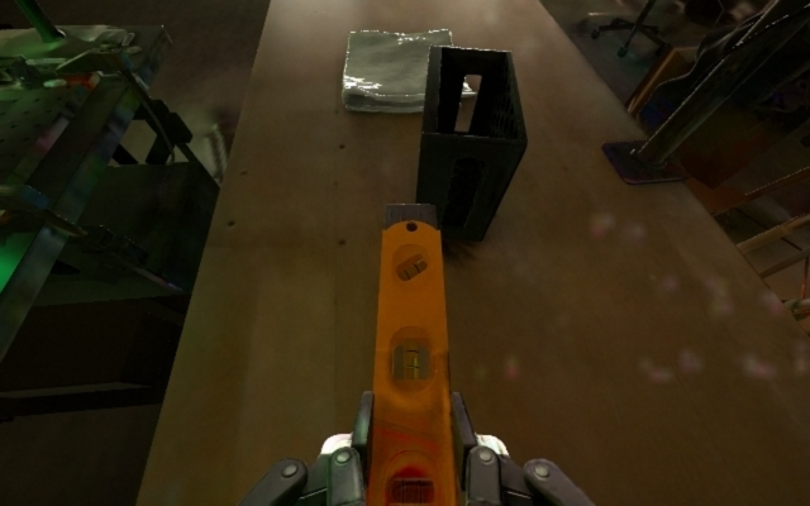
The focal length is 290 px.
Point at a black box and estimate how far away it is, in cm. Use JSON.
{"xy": [500, 151], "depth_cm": 21.3}
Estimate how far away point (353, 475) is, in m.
0.10
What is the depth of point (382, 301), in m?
0.17
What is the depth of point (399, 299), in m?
0.17
